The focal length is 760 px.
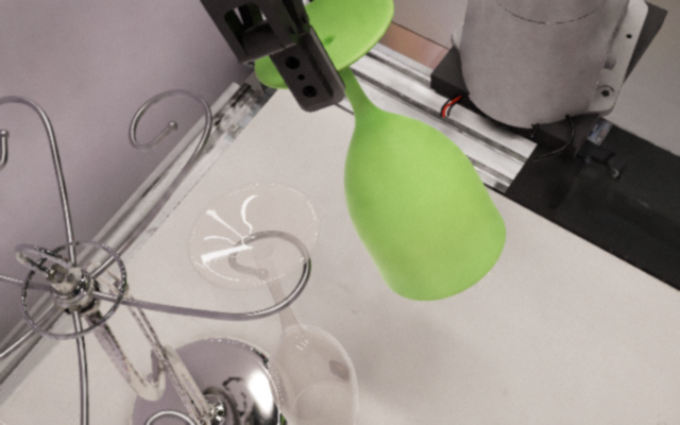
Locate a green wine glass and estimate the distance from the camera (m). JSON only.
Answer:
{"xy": [442, 231], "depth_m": 0.417}

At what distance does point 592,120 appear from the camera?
2.516 feet

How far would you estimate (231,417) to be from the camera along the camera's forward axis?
67.0 cm

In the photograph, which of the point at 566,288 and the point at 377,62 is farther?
the point at 377,62

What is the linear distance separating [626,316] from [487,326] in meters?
0.13

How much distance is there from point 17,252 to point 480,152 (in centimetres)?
53.1

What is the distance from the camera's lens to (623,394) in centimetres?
66.9

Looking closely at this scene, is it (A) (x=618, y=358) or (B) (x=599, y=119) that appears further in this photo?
(B) (x=599, y=119)

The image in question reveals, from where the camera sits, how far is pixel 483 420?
2.200 feet

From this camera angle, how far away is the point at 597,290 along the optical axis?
714mm

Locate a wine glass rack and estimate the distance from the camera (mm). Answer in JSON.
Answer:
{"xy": [203, 370], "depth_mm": 691}

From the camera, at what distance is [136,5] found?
72.4 cm

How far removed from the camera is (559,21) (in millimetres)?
657

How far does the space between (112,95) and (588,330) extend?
50.9cm

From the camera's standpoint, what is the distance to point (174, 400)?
0.68 metres

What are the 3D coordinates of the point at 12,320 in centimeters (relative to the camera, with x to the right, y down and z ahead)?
(-34.5, 11.3, 80.4)

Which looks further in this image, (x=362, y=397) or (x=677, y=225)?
(x=677, y=225)

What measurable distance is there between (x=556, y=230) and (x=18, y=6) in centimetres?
52.0

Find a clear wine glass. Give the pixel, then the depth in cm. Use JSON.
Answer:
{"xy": [235, 243], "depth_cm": 38.9}

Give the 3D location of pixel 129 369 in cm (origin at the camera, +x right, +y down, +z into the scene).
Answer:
(-12.0, 8.9, 43.6)
